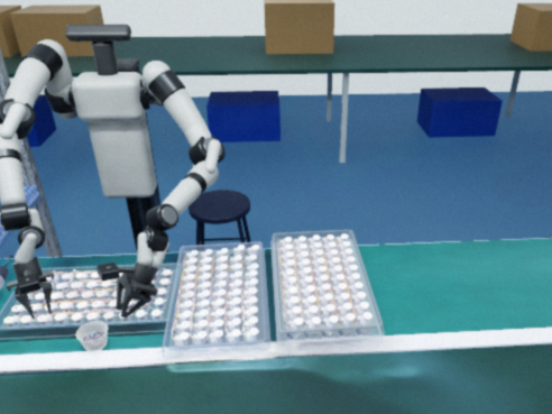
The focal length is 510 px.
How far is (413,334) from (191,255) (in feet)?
2.269

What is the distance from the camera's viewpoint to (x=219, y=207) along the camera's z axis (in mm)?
2474

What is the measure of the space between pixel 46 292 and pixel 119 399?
1.126ft

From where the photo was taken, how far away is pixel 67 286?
1442mm

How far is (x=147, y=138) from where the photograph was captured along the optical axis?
1.696 meters

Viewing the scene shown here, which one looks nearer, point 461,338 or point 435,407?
point 435,407

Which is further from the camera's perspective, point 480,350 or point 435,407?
point 480,350

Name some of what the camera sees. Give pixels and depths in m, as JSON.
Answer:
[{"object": "clear tray", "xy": [304, 333], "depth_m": 1.183}, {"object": "stool", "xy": [214, 210], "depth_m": 2.444}]

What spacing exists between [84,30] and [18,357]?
90.3 centimetres

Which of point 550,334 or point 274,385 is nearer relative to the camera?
point 274,385

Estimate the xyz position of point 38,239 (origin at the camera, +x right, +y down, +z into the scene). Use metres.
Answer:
(-0.573, 0.080, 1.265)

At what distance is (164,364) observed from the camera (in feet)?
3.925

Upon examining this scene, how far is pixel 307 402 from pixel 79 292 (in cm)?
70.9

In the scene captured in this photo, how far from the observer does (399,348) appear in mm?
1205

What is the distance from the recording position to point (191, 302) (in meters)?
1.334

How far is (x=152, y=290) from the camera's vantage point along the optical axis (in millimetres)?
1262

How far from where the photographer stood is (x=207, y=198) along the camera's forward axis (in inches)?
100.53

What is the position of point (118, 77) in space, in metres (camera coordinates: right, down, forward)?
(-0.465, -0.381, 1.547)
